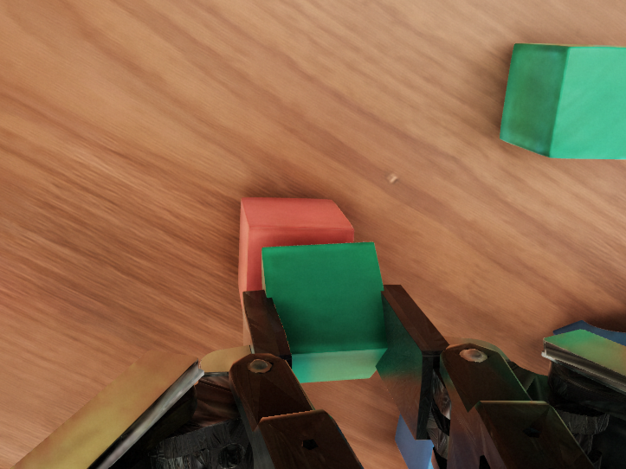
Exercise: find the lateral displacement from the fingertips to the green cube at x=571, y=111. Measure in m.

right 0.065

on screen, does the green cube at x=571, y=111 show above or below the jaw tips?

above

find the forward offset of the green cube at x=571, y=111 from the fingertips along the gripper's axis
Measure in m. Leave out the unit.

0.010

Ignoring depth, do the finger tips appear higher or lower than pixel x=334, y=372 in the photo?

higher

